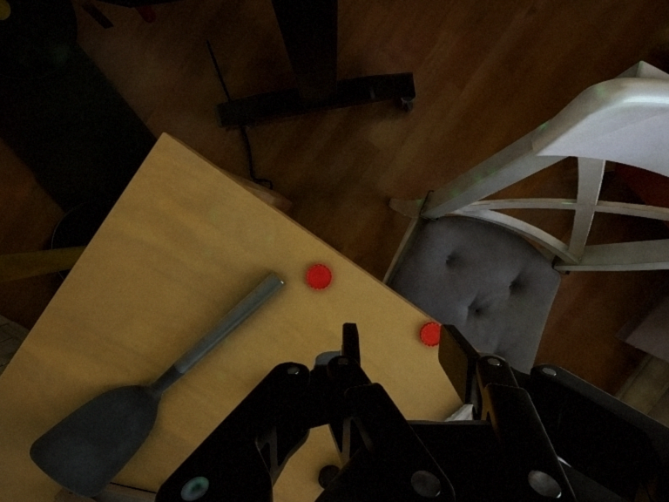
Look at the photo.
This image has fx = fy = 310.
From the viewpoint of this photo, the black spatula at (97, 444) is 38.1 cm away.
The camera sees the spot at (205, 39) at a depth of 105.5 cm.
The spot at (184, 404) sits 40.9 cm from the camera.
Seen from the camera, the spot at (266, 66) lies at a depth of 106.4 cm.
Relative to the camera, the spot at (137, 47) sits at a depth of 105.9 cm.
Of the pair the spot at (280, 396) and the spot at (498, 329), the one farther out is the spot at (498, 329).
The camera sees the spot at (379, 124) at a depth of 108.3 cm.
